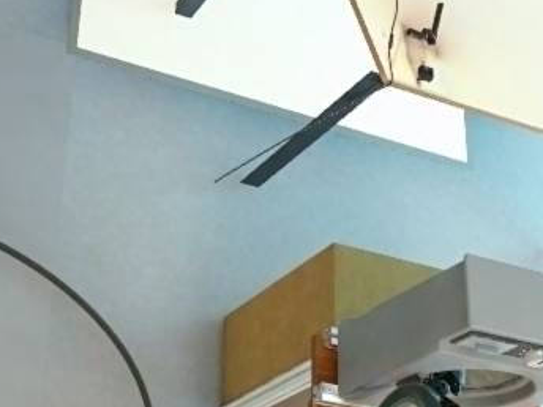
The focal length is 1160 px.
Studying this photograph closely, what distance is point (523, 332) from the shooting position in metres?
2.098

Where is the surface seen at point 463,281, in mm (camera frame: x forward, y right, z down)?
(2100, 344, 140)

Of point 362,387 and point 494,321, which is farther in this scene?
point 362,387

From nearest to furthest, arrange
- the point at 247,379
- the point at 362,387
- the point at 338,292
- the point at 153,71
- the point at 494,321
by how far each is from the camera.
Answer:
1. the point at 494,321
2. the point at 362,387
3. the point at 338,292
4. the point at 247,379
5. the point at 153,71

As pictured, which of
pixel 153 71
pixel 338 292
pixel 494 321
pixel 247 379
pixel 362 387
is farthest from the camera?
pixel 153 71

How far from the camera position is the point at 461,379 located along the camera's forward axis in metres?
2.440

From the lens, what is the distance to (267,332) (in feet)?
9.801

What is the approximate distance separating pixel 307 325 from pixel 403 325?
601mm

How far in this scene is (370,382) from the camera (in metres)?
2.295

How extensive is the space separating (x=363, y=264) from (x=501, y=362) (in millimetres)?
679

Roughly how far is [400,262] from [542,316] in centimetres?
75.4

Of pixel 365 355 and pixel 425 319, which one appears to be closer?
pixel 425 319

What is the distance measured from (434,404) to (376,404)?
300 mm

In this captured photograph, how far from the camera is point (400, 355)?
87.51 inches

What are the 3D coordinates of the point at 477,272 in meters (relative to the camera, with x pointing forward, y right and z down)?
(2.101, 0.369, 0.123)

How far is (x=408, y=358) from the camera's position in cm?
219.7

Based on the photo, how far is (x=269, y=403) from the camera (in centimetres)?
274.7

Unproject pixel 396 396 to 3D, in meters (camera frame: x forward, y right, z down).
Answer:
(2.253, 0.242, 0.374)

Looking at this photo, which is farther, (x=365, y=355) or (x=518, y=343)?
(x=365, y=355)

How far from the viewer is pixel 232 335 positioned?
3.166 meters

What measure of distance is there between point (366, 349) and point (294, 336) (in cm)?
54.1

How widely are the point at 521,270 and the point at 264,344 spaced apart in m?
0.987

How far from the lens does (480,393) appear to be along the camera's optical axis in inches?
96.04
